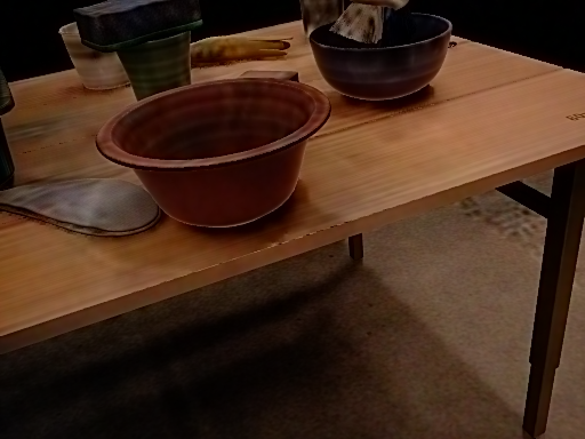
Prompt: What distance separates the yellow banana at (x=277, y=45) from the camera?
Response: 30.7 inches

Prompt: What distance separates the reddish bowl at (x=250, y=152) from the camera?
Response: 13.9 inches

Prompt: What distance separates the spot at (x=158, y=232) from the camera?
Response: 16.8 inches

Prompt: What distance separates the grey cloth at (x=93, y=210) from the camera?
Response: 17.7 inches

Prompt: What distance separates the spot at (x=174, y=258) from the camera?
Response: 15.6 inches

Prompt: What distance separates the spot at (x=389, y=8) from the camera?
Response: 22.5 inches

